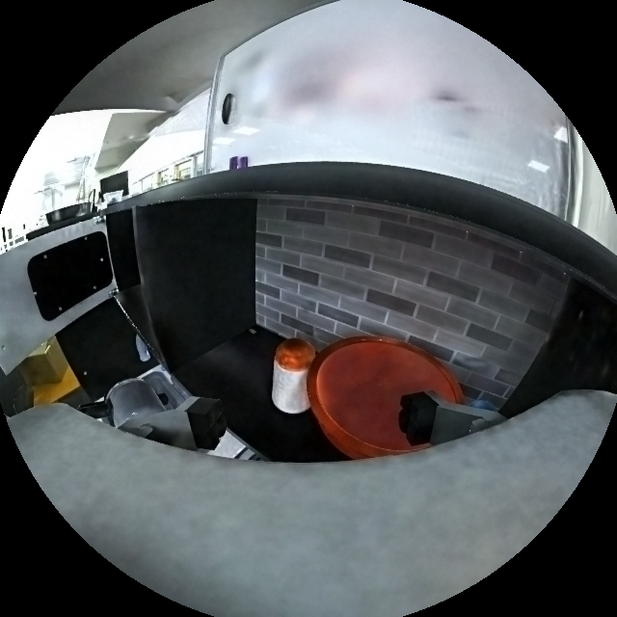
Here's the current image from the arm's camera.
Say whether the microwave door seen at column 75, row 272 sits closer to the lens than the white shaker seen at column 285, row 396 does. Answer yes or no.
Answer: no
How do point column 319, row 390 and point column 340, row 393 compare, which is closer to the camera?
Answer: Point column 319, row 390 is the nearer one.
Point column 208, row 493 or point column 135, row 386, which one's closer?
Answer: I'd say point column 208, row 493.
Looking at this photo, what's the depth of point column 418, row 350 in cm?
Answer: Close to 16 centimetres.
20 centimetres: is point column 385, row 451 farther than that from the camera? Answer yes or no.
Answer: no
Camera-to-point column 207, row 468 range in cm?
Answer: That's 3 centimetres.
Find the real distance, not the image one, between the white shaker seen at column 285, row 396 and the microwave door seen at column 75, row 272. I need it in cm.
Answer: approx 38 centimetres
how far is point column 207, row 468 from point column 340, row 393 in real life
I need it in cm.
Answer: They're about 15 centimetres apart.
